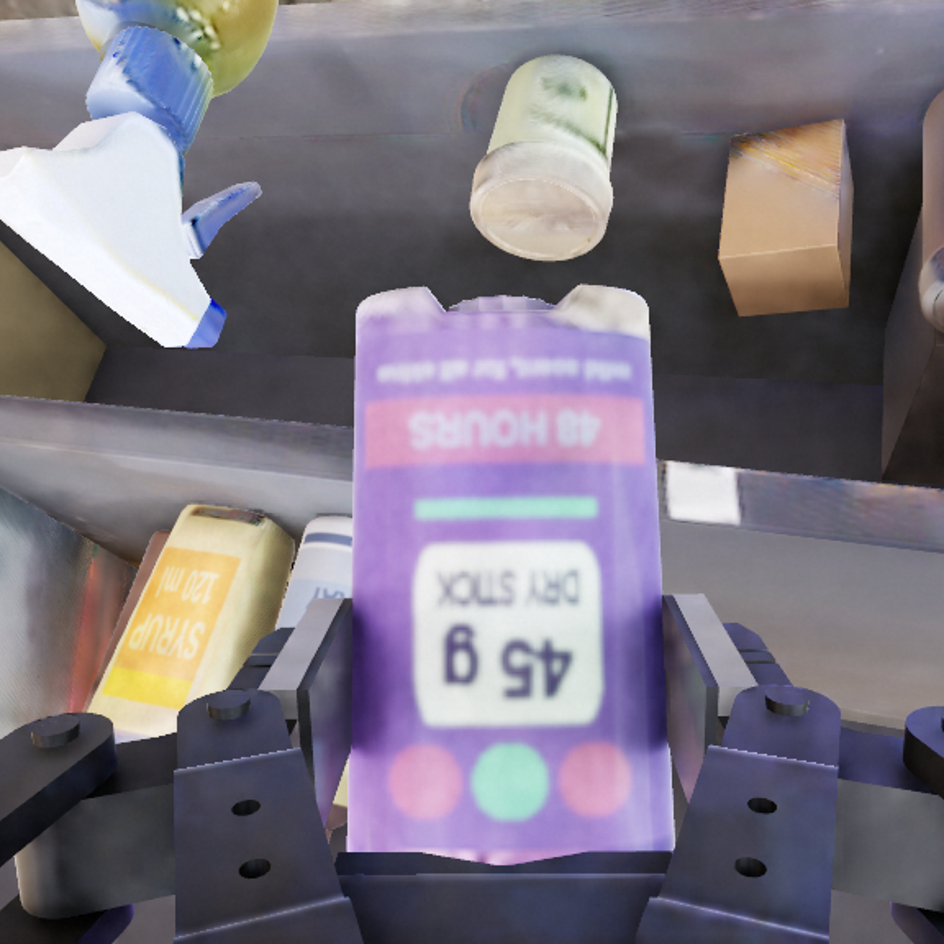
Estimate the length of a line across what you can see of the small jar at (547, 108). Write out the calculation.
Actual span ≈ 4.3 cm
Edge pixels: (503, 99), (614, 123)
Span in the image = √((614 - 503)² + (123 - 99)²) = 114 px
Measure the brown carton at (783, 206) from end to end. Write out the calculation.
Actual span ≈ 7.1 cm
Edge pixels: (777, 129), (793, 311)
Span in the image = √((793 - 777)² + (311 - 129)²) = 183 px
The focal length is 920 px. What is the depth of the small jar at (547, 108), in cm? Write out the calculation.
Distance = focal length × actual span / span in the image = 920 × 4.3 / 114 = 34.7 cm
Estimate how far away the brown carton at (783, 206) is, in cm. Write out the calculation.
Distance = focal length × actual span / span in the image = 920 × 7.1 / 183 = 35.7 cm
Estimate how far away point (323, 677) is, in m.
0.127
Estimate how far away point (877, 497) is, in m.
0.249
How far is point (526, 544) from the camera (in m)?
0.142
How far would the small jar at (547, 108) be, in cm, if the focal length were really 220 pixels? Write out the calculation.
Distance = focal length × actual span / span in the image = 220 × 4.3 / 114 = 8.3 cm
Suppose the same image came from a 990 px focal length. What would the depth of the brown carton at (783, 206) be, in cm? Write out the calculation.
Distance = focal length × actual span / span in the image = 990 × 7.1 / 183 = 38.4 cm
